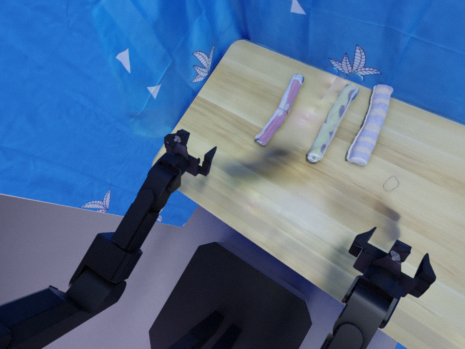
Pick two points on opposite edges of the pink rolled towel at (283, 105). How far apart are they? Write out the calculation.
Physical span: about 26.1 cm
Edges: (260, 143), (302, 75)
Apparent span = sqrt((302 - 260)^2 + (143 - 75)^2) = 80 px
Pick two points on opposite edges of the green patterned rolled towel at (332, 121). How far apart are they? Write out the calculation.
Physical span: about 26.6 cm
Edges: (310, 161), (353, 84)
Apparent span = sqrt((353 - 310)^2 + (161 - 84)^2) = 88 px
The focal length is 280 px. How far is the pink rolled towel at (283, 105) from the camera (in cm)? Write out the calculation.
Distance = focal length * physical span / apparent span = 280 * 26.1 / 80 = 91.3 cm
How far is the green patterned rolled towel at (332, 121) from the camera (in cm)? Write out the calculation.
Distance = focal length * physical span / apparent span = 280 * 26.6 / 88 = 84.6 cm
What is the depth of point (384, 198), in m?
0.778
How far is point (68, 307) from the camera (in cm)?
53.1
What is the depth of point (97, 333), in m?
1.705
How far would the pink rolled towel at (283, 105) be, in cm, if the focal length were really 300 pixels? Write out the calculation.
Distance = focal length * physical span / apparent span = 300 * 26.1 / 80 = 97.9 cm
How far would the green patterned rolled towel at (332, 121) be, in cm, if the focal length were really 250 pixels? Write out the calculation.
Distance = focal length * physical span / apparent span = 250 * 26.6 / 88 = 75.6 cm
